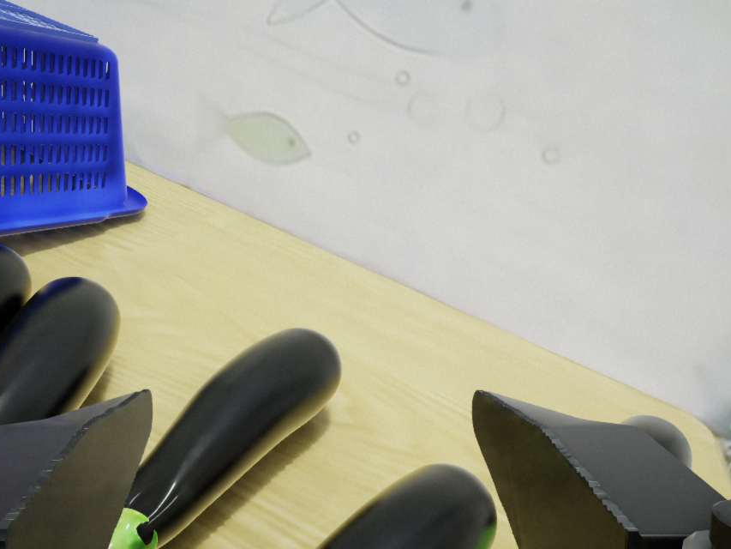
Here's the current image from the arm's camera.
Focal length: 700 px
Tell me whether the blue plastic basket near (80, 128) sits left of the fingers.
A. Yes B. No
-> A. Yes
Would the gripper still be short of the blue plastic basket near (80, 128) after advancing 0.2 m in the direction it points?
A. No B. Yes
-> B. Yes
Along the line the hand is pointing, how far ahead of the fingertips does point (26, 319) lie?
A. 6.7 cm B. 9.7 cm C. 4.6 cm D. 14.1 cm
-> D. 14.1 cm
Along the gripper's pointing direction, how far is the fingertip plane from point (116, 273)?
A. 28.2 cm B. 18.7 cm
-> A. 28.2 cm
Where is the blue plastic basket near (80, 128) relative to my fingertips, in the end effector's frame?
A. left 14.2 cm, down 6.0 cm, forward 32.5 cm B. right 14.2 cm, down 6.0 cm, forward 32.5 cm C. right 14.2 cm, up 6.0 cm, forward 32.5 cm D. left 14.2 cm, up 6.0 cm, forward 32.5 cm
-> D. left 14.2 cm, up 6.0 cm, forward 32.5 cm
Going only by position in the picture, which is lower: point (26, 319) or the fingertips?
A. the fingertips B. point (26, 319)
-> A. the fingertips
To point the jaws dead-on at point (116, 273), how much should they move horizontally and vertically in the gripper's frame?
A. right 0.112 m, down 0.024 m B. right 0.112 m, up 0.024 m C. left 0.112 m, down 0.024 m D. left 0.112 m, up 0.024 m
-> C. left 0.112 m, down 0.024 m
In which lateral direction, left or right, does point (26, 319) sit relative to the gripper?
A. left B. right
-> A. left
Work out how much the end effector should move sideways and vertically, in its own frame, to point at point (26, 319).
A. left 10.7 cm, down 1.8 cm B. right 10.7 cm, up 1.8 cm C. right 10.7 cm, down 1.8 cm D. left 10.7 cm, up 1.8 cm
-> A. left 10.7 cm, down 1.8 cm
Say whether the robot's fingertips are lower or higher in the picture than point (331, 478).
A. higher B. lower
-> A. higher
